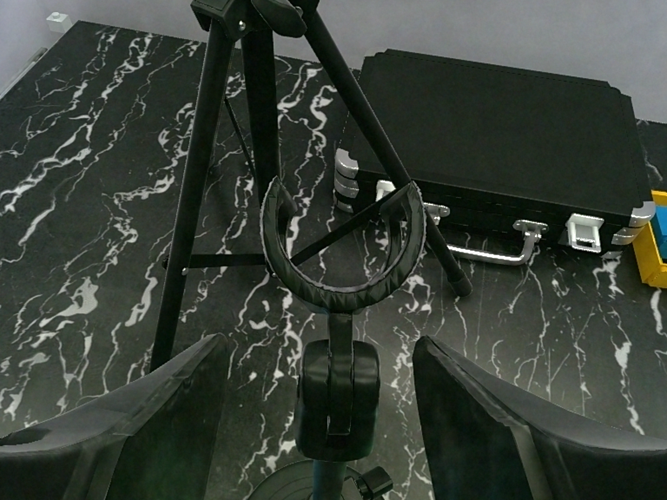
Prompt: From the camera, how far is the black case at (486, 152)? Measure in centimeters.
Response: 51.5 centimeters

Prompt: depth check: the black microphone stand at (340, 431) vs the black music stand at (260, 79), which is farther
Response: The black music stand

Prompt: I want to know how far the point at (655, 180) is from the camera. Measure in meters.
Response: 0.592 meters

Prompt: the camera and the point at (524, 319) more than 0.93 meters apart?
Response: No

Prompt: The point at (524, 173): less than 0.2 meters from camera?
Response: No

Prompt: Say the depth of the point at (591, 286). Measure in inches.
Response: 19.8 inches

